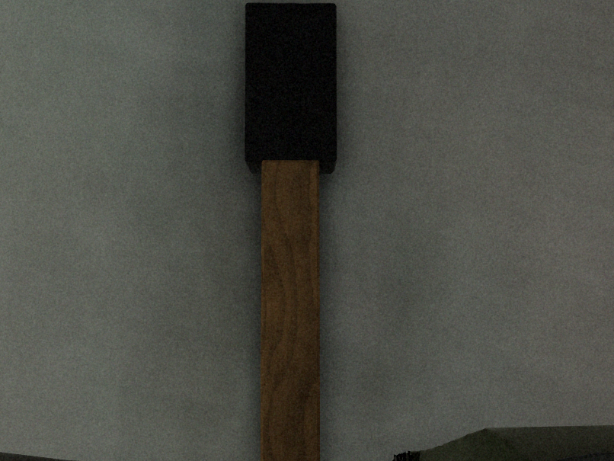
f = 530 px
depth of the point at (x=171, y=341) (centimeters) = 16.6
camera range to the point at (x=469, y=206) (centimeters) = 17.2
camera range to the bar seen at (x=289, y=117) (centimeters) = 14.9
